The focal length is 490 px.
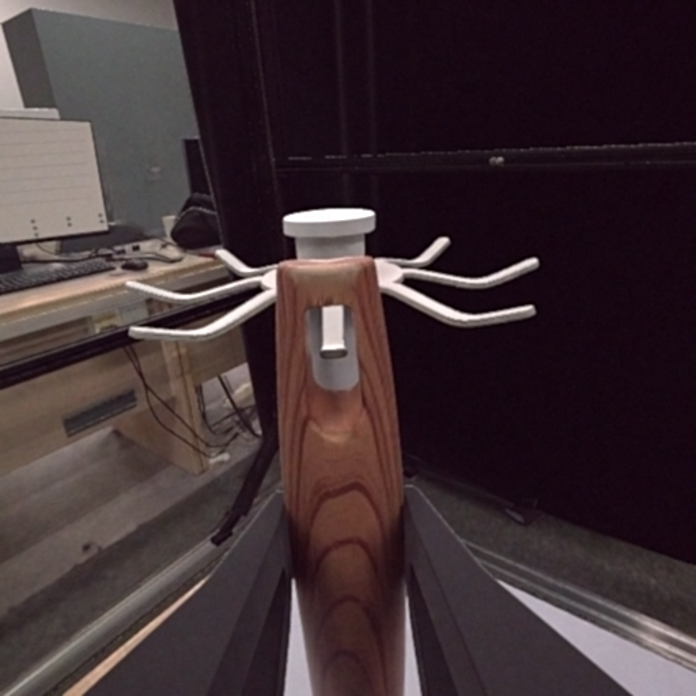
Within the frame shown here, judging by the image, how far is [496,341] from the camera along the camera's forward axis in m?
1.30

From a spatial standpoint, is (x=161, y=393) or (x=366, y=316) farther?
(x=161, y=393)

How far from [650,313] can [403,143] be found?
0.75m

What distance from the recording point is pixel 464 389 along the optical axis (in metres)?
1.42

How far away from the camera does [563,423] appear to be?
52.09 inches

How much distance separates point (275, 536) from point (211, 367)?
1728mm

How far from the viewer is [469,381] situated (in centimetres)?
139.7

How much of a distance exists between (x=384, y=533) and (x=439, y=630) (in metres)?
0.03

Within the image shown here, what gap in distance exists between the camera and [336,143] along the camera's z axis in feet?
5.24

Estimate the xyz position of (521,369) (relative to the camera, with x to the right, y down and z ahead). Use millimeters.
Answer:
(462, 56, 1302)

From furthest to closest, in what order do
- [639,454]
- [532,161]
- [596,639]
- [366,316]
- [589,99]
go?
[639,454], [589,99], [532,161], [596,639], [366,316]

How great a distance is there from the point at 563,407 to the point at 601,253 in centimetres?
41.7

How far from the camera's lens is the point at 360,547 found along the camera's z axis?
91mm

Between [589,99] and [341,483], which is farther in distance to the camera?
[589,99]

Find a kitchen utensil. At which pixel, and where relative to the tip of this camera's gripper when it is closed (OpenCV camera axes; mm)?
(321, 469), offset (-4, -14, -21)

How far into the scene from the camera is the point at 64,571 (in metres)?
1.36

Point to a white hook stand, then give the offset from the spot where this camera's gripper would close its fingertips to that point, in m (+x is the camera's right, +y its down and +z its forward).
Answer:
[392,284], offset (0.012, -0.051, 0.020)

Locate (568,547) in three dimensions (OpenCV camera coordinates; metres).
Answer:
(0.604, 0.545, 1.338)

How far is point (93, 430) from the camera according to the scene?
4.733ft
